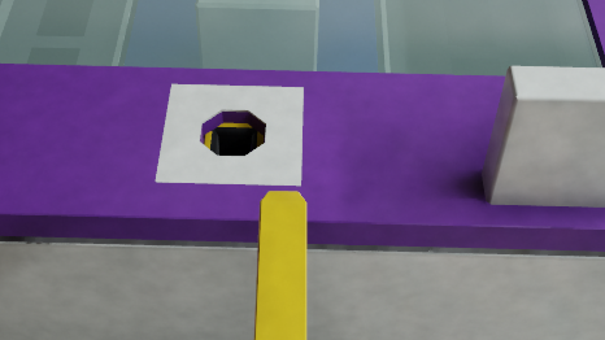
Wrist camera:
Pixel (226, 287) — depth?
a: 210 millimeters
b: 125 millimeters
a: 210 millimeters
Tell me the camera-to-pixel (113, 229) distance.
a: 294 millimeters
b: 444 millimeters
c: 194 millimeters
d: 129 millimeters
c: 194 millimeters
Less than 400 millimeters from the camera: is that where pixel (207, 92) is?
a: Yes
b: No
a: Yes
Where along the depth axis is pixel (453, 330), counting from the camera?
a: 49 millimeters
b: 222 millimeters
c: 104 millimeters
b: 222 millimeters
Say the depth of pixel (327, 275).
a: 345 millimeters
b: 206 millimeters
b: 206 millimeters
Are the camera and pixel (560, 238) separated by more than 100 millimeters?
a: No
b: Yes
b: Yes
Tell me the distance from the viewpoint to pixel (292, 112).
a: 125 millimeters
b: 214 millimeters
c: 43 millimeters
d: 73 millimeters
b: 214 millimeters
